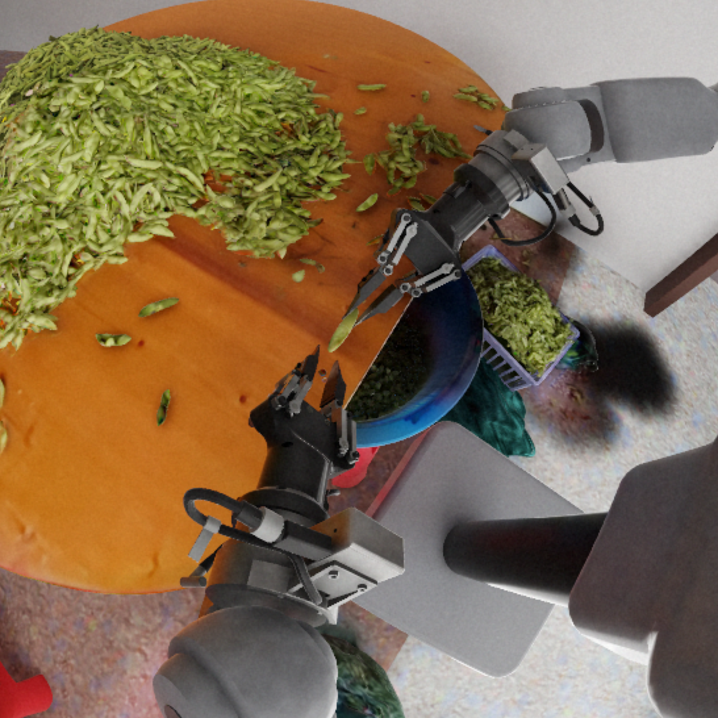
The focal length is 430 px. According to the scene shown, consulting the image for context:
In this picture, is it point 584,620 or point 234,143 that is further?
point 234,143

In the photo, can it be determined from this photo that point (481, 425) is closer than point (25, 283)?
No

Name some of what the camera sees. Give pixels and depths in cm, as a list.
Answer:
- red stool (38,700): 70.0 cm
- green pods (384,155): 57.8 cm

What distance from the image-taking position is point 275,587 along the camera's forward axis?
19.2 cm

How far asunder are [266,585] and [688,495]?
32.8cm

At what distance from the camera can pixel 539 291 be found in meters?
1.187

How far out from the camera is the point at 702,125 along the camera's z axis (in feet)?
1.045

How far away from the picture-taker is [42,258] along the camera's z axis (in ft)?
1.426

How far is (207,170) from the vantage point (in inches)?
21.20

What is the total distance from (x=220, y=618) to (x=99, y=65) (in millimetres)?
691

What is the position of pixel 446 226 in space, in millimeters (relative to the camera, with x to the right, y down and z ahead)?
(83, -126, 386)

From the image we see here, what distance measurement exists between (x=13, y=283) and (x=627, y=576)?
2.449 feet

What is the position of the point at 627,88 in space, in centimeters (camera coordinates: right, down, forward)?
(27.7, -28.5, 31.8)

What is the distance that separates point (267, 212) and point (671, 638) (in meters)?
0.569

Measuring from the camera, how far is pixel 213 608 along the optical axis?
0.757 ft

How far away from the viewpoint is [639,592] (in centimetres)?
24.6

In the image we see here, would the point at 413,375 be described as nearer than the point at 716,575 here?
No

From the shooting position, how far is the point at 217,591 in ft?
0.689
